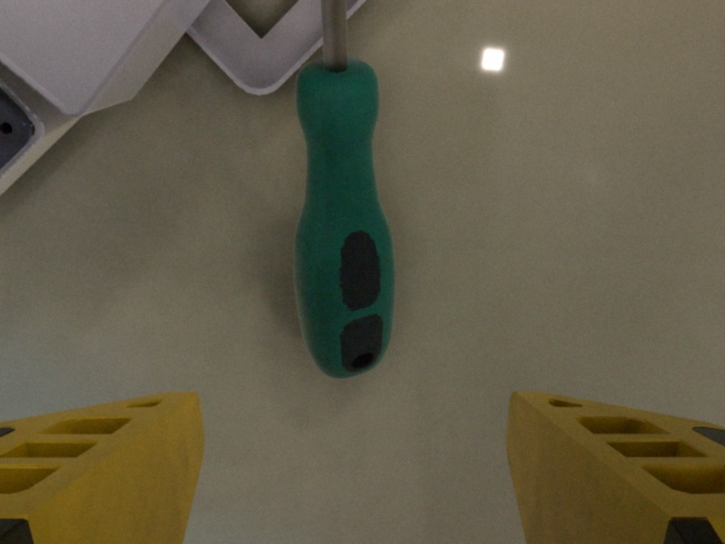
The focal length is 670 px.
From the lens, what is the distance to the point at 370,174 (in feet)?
0.555

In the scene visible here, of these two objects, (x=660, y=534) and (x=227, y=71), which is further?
(x=227, y=71)

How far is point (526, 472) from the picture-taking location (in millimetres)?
120

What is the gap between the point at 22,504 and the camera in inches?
2.81

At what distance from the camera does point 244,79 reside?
0.190m

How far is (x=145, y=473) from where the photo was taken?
101 mm

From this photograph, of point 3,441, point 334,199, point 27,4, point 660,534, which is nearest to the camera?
point 660,534

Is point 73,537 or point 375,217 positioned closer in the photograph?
point 73,537

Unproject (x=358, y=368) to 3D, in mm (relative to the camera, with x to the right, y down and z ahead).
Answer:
(-1, 30, 208)

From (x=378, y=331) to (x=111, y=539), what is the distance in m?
0.118

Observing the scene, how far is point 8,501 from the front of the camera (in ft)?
0.238

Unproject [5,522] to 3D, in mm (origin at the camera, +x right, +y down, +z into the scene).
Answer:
(-36, 25, 67)

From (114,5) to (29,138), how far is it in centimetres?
4.8

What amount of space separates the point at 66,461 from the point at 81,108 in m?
0.090

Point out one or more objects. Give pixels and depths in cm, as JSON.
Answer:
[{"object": "green screwdriver", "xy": [335, 315], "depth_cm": 18.9}]

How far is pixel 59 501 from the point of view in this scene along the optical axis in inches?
2.95

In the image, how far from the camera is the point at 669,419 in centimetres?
10.6
